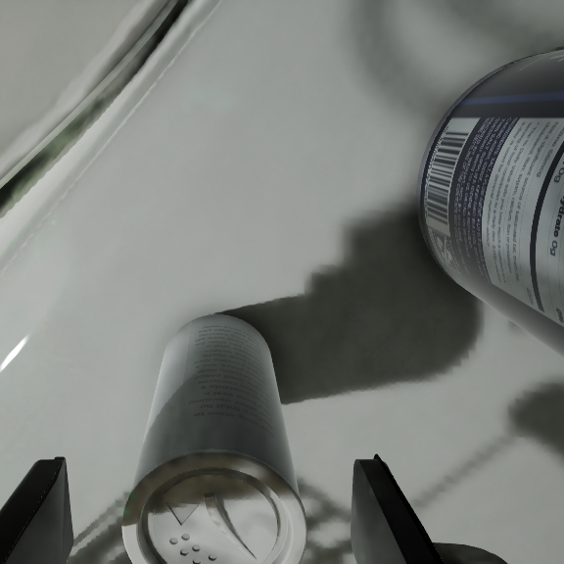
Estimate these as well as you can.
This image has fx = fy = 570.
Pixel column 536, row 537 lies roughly 17.7 centimetres from the fingertips.
